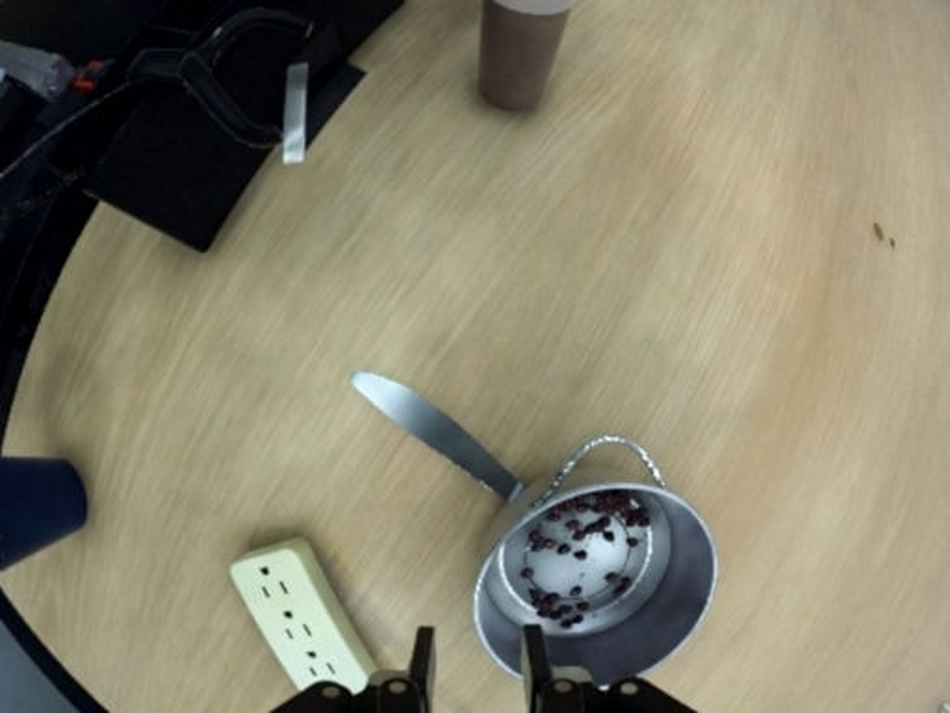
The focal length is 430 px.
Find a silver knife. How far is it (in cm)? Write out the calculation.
Position in the image: (433, 426)
Opposite edges: (428, 445), (448, 416)
Size in the image = sqrt((448 - 428)^2 + (445 - 416)^2) = 35 px
Physical size: about 2.0 cm
Distance = focal length * physical size / size in the image = 430 * 2.0 / 35 = 24.6 cm
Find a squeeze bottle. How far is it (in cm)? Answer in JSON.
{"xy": [526, 36], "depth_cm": 17.5}
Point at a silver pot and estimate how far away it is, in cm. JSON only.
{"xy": [672, 600], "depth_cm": 19.6}
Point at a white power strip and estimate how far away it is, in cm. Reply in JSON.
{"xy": [295, 580], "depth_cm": 19.8}
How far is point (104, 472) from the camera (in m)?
0.216
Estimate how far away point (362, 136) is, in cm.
24.3
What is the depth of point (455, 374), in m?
0.233
